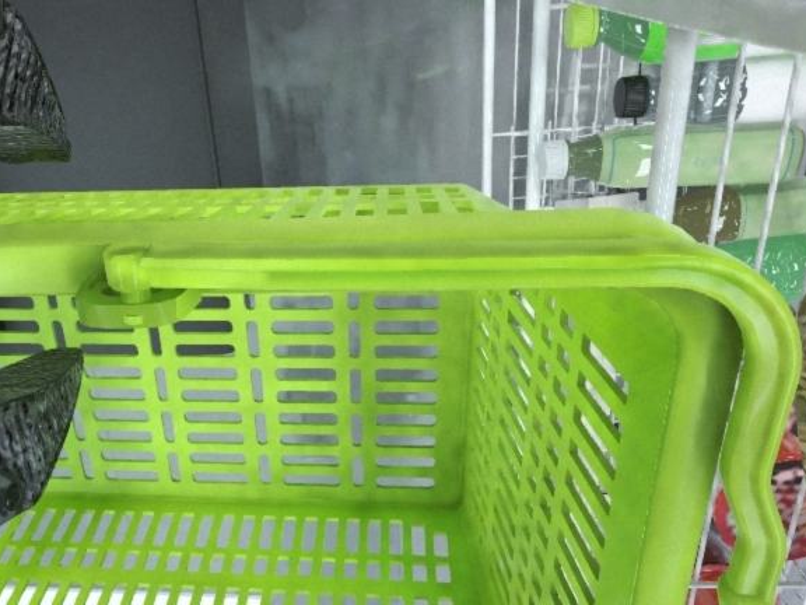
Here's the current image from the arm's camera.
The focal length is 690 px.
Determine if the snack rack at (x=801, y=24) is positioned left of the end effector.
no
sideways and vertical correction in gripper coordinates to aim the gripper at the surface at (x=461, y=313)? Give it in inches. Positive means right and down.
[5.0, 1.1]
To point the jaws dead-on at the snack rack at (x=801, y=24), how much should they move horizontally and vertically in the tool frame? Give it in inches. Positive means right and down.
[8.2, -2.6]
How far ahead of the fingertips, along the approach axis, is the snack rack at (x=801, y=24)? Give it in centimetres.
3.0
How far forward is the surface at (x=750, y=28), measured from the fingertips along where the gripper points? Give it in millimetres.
57
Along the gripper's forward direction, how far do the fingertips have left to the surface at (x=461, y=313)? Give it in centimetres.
16.0
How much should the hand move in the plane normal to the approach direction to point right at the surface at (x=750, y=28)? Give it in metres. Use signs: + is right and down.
[0.207, -0.074]
